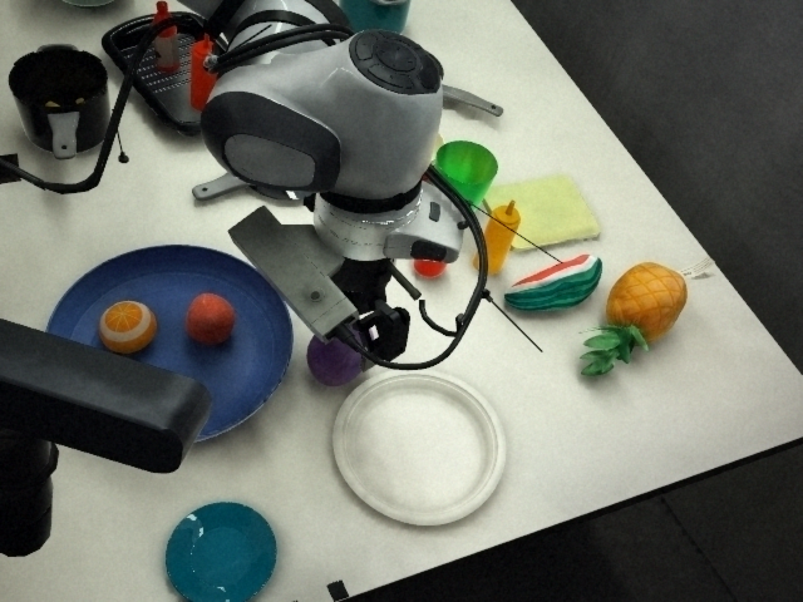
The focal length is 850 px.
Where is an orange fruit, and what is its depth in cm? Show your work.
Pixel: (124, 327)
Opposite edges: (99, 327), (156, 327)
Apparent span = 156 − 99 = 57 px
True span ≈ 5.7 cm
Distance = focal length × true span / apparent span = 850 × 5.7 / 57 = 85.0 cm
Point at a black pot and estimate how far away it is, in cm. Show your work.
Pixel: (50, 65)
Opposite edges: (46, 45), (82, 151)
Apparent span = √((82 − 46)² + (151 − 45)²) = 112 px
True span ≈ 14.5 cm
Distance = focal length × true span / apparent span = 850 × 14.5 / 112 = 110.0 cm
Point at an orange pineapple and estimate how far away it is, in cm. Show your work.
Pixel: (634, 322)
Opposite edges: (584, 374), (673, 269)
Apparent span = √((673 − 584)² + (374 − 269)²) = 138 px
True span ≈ 16.4 cm
Distance = focal length × true span / apparent span = 850 × 16.4 / 138 = 101.0 cm
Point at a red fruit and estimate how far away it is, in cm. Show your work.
Pixel: (210, 309)
Opposite edges: (199, 341), (221, 297)
Apparent span = √((221 − 199)² + (341 − 297)²) = 49 px
True span ≈ 5.1 cm
Distance = focal length × true span / apparent span = 850 × 5.1 / 49 = 88.5 cm
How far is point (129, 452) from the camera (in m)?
0.373
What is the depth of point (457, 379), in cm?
91.9
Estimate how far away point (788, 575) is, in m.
1.489
